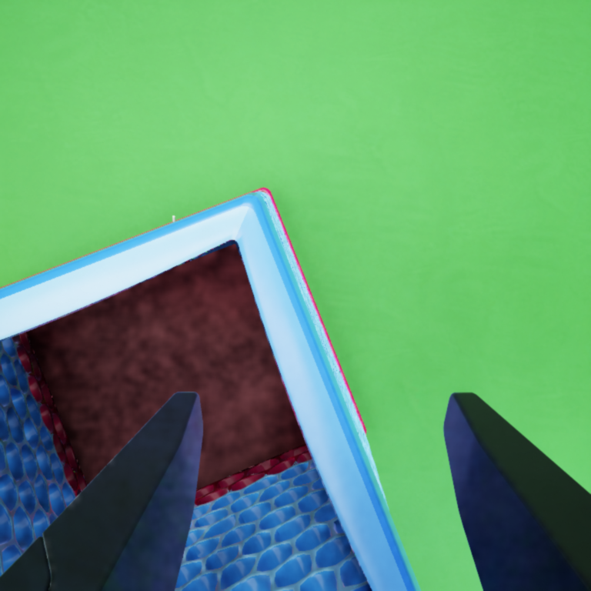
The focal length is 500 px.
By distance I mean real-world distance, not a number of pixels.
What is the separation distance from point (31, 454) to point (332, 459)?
0.438 ft

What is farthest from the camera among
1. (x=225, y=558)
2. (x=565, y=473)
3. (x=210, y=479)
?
(x=210, y=479)

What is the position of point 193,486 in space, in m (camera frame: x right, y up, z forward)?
(-0.018, -0.033, 0.086)

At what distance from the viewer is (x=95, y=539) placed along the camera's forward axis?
60 mm

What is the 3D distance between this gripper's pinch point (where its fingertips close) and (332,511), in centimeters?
7.7

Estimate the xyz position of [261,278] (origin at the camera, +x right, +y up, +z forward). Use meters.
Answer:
(-0.006, 0.003, 0.091)

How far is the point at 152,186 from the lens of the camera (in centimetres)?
23.7

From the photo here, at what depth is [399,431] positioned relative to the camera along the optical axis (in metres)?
0.241

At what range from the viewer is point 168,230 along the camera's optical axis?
0.090 metres

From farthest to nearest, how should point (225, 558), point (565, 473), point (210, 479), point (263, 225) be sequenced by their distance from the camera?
point (210, 479) → point (225, 558) → point (263, 225) → point (565, 473)

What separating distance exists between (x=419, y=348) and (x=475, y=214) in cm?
7.2

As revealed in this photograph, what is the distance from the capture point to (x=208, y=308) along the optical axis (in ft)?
0.766

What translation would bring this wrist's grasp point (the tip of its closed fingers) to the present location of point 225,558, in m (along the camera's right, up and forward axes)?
(-0.027, -0.059, 0.060)

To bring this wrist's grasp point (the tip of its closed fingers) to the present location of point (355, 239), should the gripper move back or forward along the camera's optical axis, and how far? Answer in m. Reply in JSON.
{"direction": "forward", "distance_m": 0.148}

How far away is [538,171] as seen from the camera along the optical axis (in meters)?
0.250

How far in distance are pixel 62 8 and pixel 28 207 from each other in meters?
0.096

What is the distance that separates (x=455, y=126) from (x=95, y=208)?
0.589 feet

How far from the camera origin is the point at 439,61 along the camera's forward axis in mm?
248

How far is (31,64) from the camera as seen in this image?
0.774 feet

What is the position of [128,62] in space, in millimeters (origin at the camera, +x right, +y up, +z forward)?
(-80, 111, 239)

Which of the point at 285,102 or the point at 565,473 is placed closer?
the point at 565,473

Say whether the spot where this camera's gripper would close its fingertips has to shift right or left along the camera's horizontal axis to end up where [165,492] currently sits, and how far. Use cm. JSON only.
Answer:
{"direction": "left", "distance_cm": 2.4}

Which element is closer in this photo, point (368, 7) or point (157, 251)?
point (157, 251)

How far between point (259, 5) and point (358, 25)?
50 millimetres

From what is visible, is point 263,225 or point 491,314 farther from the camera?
point 491,314

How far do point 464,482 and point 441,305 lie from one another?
0.168m

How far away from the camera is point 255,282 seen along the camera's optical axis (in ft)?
0.297
